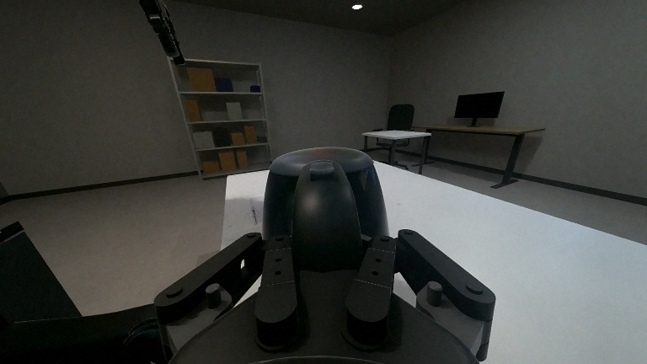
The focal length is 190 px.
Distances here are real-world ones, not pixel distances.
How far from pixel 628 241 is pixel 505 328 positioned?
418 millimetres

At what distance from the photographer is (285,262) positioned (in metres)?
0.080

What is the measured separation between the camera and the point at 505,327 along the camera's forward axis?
0.240 m

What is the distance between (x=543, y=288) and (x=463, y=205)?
0.931 feet

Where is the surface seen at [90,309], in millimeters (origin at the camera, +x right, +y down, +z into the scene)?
(-1345, 737, 1082)

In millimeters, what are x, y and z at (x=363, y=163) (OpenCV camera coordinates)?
(38, -18, 179)

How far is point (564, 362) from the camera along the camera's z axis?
0.205m

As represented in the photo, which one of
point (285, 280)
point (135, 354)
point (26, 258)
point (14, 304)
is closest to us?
point (285, 280)

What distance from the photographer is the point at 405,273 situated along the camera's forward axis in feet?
0.355

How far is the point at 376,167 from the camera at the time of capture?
94.7 cm

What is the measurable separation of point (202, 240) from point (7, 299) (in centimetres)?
128.7

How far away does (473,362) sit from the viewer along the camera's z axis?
1.86 inches

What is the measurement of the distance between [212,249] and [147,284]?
408mm

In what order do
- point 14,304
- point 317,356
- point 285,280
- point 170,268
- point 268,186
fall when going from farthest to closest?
point 170,268
point 14,304
point 268,186
point 285,280
point 317,356

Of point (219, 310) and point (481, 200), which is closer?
point (219, 310)

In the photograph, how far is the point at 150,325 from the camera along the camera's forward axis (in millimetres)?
416

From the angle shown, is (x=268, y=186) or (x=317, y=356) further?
(x=268, y=186)

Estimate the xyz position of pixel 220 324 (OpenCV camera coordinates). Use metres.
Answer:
(-0.032, 0.044, 0.058)

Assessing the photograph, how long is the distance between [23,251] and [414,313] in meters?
0.919

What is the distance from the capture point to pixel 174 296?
0.068m

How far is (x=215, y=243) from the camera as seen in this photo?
1.606m

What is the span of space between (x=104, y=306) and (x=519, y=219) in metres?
1.989

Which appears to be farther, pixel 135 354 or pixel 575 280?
pixel 135 354
